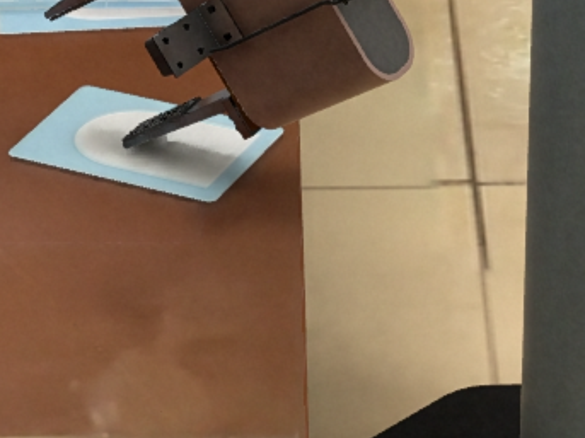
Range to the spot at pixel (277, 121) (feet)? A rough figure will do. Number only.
7

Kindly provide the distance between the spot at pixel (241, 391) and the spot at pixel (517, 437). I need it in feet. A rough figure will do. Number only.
4

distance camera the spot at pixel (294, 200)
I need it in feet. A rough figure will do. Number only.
8

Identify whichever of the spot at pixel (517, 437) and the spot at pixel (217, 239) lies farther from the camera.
spot at pixel (517, 437)

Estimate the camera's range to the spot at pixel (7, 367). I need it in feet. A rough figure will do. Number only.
7

